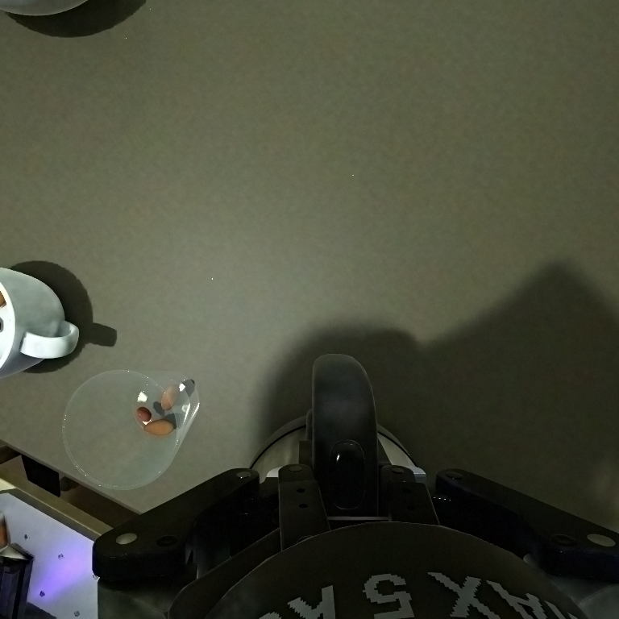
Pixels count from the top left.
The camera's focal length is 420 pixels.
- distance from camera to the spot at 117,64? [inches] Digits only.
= 13.8
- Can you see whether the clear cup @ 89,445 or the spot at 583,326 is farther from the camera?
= spot at 583,326
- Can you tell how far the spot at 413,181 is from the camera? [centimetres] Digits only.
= 34.0
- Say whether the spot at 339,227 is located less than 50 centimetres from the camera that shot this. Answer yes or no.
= Yes
